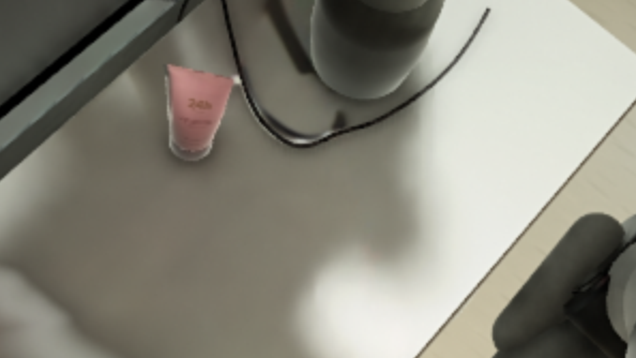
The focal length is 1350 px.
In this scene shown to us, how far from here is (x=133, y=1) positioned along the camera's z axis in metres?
1.042

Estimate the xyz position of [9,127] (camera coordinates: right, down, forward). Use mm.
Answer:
(-227, -38, 1013)

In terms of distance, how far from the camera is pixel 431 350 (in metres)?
1.904

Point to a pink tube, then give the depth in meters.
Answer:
[200, 95], 1.076 meters

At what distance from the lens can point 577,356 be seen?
0.788 meters

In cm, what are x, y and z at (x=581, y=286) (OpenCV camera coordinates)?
(15.1, 6.2, 76.8)

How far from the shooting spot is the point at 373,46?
1102 millimetres

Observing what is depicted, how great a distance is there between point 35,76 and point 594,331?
0.464m

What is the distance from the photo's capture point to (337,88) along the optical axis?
1.197 metres

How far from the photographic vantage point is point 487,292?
6.400ft

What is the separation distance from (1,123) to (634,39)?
1399 millimetres

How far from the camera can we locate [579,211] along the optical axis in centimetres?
202.4

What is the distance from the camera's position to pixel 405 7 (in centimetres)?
106.9
